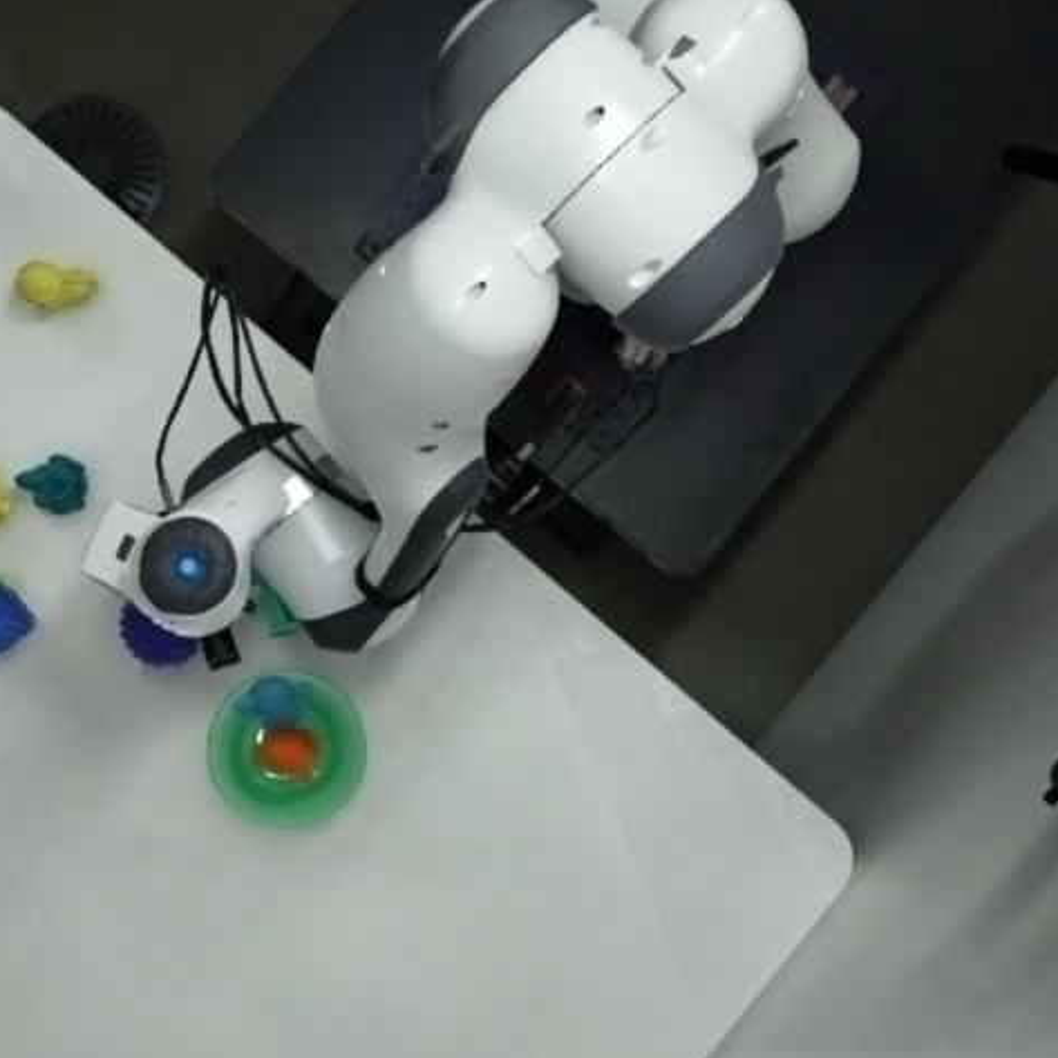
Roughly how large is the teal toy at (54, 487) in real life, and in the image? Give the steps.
Actual size ~ 5.9 cm
Edge pixels: (37, 505), (79, 463)
Size in pixels = sqrt((79 - 37)**2 + (505 - 463)**2) = 59 px
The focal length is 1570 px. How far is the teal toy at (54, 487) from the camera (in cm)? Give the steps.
Distance = focal length * actual size / size in pixels = 1570 * 5.9 / 59 = 157.0 cm
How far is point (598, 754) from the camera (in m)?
1.599
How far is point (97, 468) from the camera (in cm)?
156.8
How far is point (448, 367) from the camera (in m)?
0.850
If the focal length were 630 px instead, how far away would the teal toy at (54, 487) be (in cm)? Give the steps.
Distance = focal length * actual size / size in pixels = 630 * 5.9 / 59 = 63.0 cm
